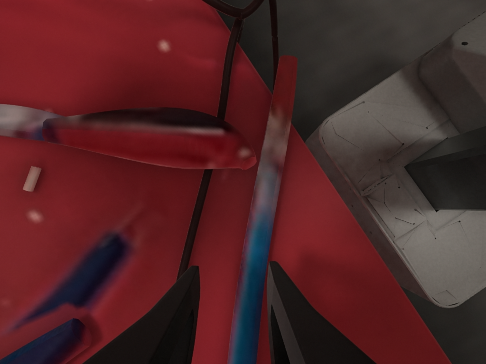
How much should the claw move across and up or down to aim at the short pale cylinder at pixel (30, 179)? Use mm.
left by 108 / up by 14

Does aligning the hand with the spot at pixel (129, 136) involve moving right?
No.

Does the robot need to move its hand up or down, as its camera sees things, to point at the spot at pixel (171, 131)?
up

In tool terms, how much left/right and up/down until the tool tip points at the long blue rod at pixel (252, 281)? Use mm.
right by 8 / down by 27

Give the along-axis distance from the fingertip plane to the short pale cylinder at pixel (30, 179). Use mm. Digits only.
54

State the distance between the gripper fingertips and the spot at pixel (188, 236). Use mm. Digits only.
46

left or right of the jaws: the spot at pixel (171, 131)
left

